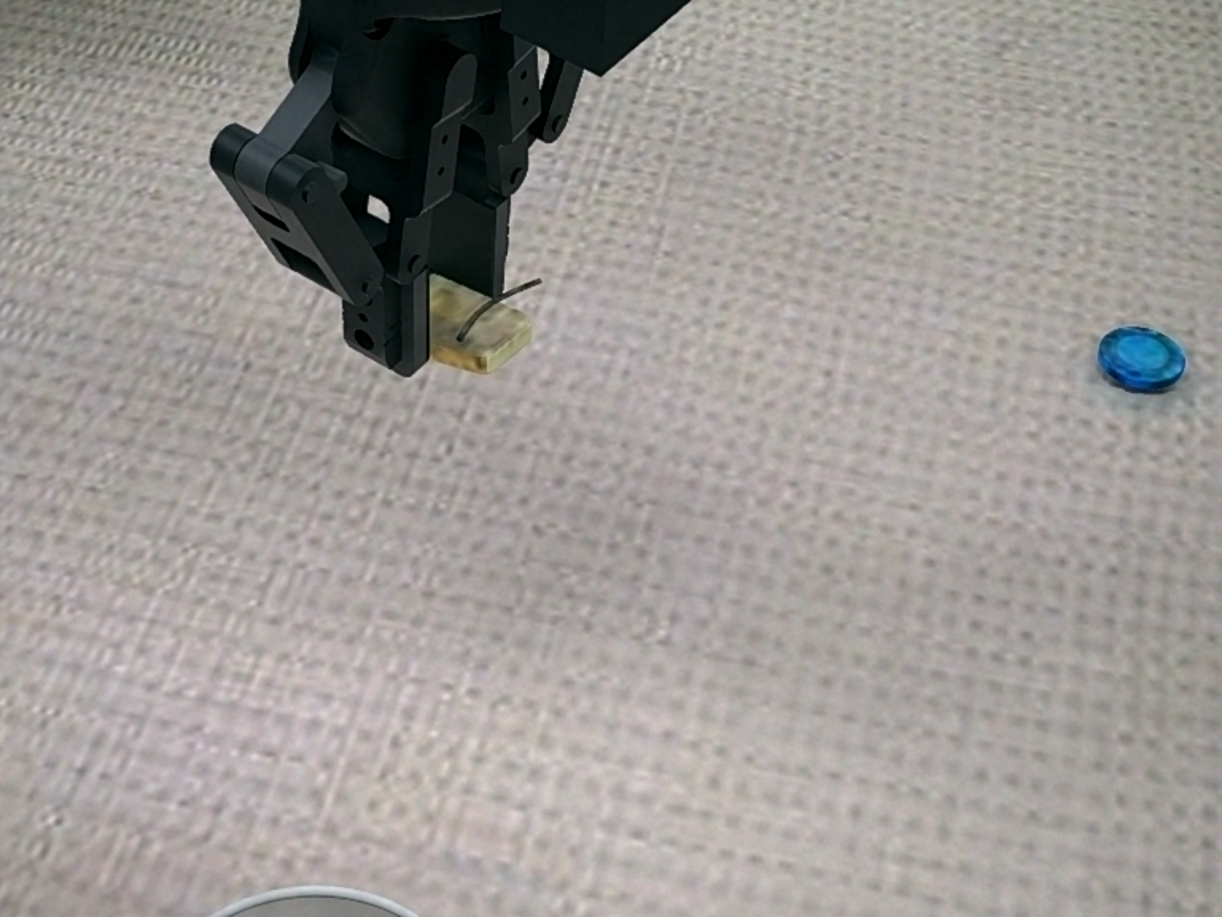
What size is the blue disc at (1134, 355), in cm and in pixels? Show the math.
Actual span ~ 3.0 cm
Opposite edges: (1099, 344), (1183, 372)
Apparent span = sqrt((1183 - 1099)**2 + (372 - 344)**2) = 89 px
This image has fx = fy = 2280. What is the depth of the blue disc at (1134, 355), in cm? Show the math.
Depth = focal length * actual span / apparent span = 2280 * 3.0 / 89 = 76.9 cm
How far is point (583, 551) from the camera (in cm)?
69.7
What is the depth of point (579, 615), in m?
0.678
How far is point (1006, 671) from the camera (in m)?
0.672
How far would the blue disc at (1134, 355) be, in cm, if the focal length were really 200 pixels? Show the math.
Depth = focal length * actual span / apparent span = 200 * 3.0 / 89 = 6.7 cm
